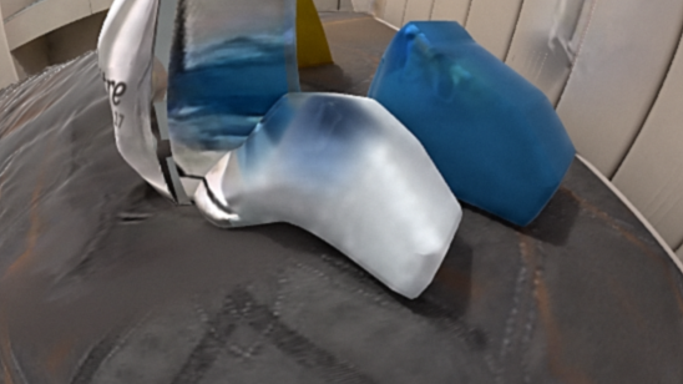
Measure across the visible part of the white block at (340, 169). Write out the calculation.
Real size: about 12.1 cm
Edge pixels: (316, 235), (368, 98)
Size in the image = sqrt((368 - 316)^2 + (235 - 98)^2) = 147 px
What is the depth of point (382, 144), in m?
0.194
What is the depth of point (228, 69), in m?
0.208
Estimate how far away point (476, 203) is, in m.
0.287
